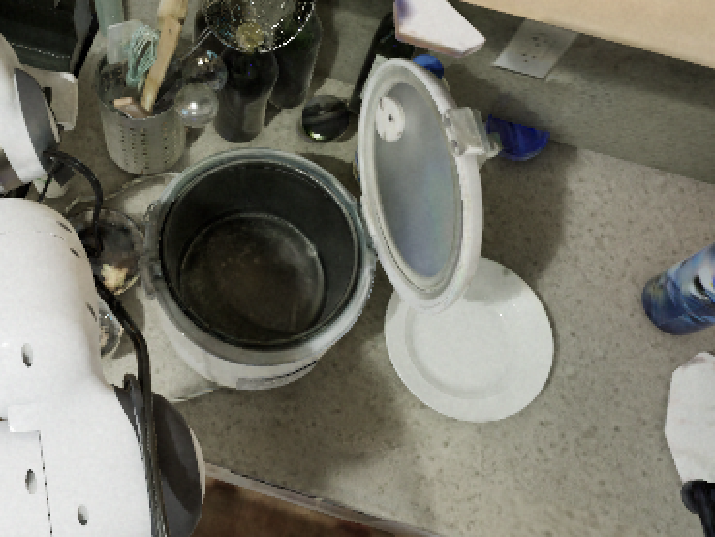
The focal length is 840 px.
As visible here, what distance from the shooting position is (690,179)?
1.38 meters

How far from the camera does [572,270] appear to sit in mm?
1294

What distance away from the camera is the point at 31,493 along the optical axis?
1.687ft

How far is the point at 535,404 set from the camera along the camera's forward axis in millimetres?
1222

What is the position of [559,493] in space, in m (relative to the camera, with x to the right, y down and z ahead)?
(0.256, 0.290, 1.192)

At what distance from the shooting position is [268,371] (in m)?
0.99

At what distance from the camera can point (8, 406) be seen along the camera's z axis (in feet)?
1.74

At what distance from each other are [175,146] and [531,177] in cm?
54.3

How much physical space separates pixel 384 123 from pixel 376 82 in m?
0.05

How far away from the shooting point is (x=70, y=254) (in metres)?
0.59

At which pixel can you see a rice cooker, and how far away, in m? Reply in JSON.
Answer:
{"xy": [227, 251], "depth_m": 1.118}

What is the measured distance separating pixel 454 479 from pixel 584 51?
1.919ft

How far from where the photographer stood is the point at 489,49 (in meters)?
1.17

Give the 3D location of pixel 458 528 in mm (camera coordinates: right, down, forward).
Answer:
(123, 331, 1152)
